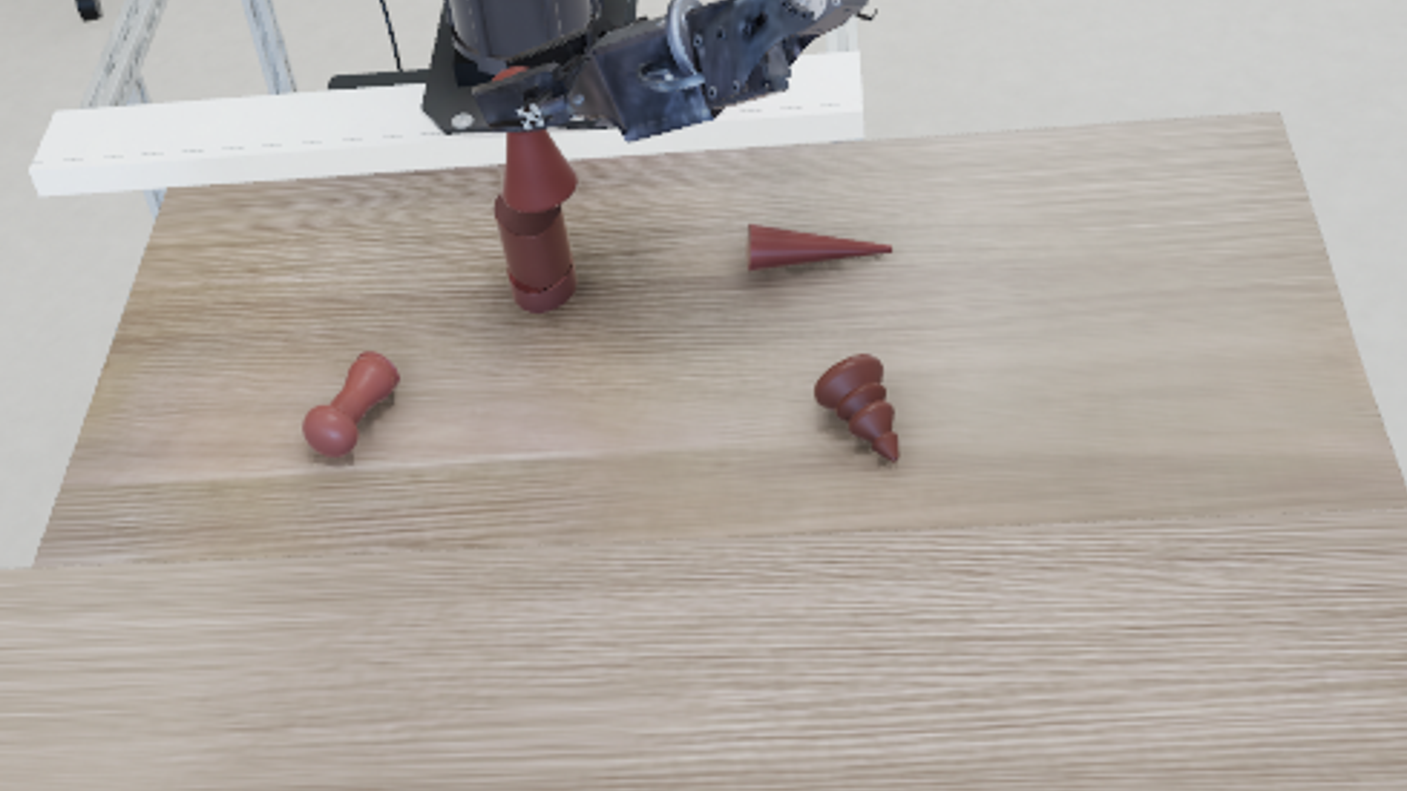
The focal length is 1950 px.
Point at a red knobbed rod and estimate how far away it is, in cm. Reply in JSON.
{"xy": [375, 381], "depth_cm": 96.1}
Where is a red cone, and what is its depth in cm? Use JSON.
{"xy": [809, 245], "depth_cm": 100.7}
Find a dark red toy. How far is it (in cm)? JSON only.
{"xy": [855, 407], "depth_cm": 90.9}
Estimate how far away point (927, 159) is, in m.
1.070
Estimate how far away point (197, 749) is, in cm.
67.4
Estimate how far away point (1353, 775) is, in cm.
61.5
